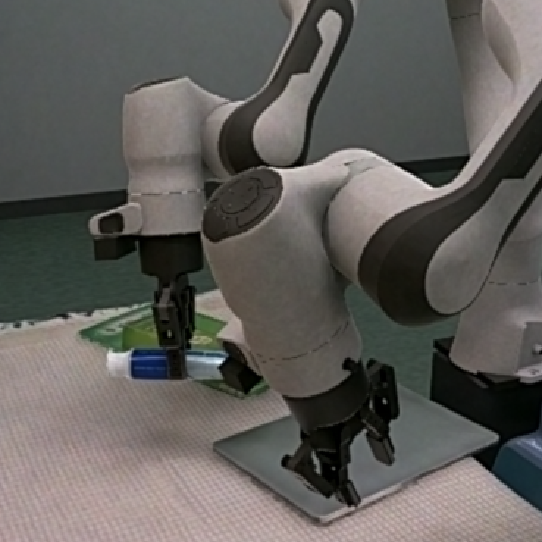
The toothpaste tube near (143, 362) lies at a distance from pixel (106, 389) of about 0.25 m.
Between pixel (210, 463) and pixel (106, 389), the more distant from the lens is pixel (106, 389).
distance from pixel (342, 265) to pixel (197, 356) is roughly 0.48 m
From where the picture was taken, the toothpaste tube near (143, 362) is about 1.23 m away.
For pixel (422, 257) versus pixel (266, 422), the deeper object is pixel (266, 422).
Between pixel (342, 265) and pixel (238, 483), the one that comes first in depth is pixel (342, 265).
